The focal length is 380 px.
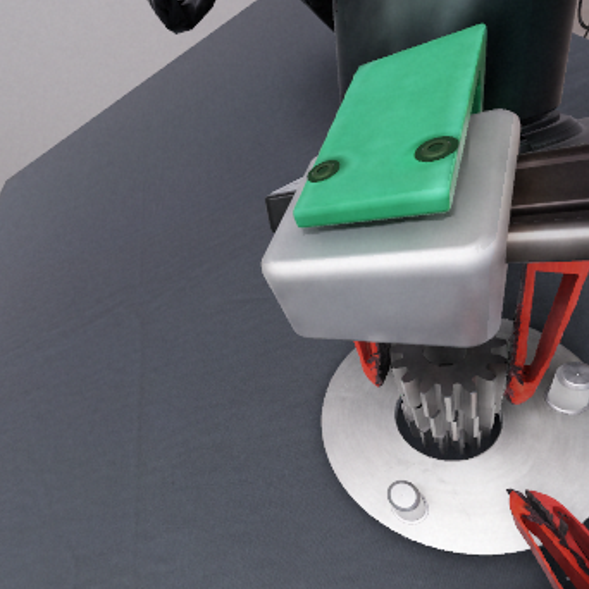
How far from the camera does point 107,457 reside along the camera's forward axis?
27.9cm

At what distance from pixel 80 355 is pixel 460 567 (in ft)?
1.231

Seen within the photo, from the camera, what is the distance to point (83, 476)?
27.3 cm

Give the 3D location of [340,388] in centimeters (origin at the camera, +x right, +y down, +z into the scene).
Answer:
(2.2, 6.7, 25.3)

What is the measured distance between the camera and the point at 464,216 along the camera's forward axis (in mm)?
70

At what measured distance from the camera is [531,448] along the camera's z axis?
204mm

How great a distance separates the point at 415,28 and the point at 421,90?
3.0 cm

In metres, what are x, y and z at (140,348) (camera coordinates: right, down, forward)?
(-0.161, 0.060, 0.349)

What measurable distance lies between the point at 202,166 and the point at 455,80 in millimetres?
488

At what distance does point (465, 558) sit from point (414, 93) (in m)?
0.200

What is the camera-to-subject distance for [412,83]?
93mm

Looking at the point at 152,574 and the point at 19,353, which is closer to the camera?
the point at 152,574

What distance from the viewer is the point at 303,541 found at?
0.671ft

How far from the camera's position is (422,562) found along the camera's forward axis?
7.38 inches

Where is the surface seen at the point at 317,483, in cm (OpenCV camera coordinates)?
(0.8, 11.9, 22.4)

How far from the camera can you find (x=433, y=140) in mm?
77

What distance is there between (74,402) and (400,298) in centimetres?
37.1

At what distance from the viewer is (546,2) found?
0.364 feet

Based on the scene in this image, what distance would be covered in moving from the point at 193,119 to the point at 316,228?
635 mm
